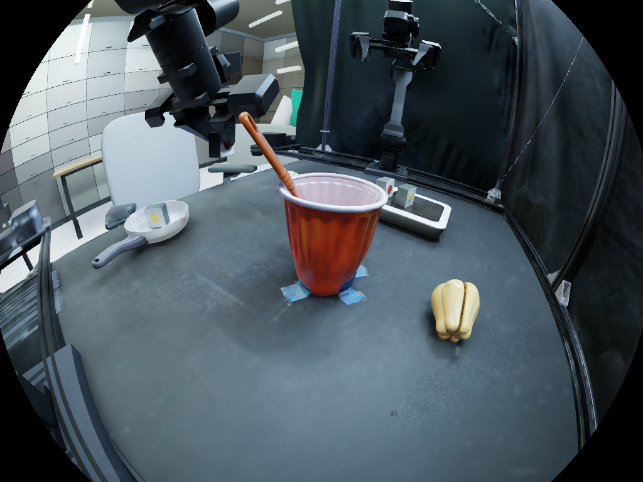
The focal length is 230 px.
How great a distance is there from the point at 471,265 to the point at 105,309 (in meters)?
0.50

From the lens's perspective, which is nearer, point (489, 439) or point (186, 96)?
point (489, 439)

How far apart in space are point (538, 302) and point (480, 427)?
0.815 feet

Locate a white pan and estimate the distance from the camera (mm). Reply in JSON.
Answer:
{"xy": [134, 228], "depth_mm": 300}

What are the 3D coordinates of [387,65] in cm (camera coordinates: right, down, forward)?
(26.3, -70.3, 70.5)

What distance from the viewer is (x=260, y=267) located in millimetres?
271

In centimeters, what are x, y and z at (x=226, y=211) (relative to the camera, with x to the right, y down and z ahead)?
(-17.5, -5.5, 39.7)

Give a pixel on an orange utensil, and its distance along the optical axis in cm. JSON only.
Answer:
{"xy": [258, 138], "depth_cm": 16.2}

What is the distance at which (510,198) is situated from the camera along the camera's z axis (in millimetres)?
559

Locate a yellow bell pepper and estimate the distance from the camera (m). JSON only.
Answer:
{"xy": [473, 303], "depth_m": 0.178}

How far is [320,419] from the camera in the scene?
0.13m

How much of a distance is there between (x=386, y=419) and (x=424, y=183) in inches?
26.86

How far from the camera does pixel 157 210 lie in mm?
307

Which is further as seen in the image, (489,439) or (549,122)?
(549,122)

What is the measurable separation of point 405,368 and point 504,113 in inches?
35.61

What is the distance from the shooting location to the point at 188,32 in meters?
0.13

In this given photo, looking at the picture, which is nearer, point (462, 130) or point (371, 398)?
point (371, 398)

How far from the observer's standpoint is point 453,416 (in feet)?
0.40

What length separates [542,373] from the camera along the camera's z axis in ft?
0.45

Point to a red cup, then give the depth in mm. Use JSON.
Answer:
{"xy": [332, 223], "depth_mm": 174}

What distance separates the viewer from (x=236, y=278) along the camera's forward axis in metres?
0.25
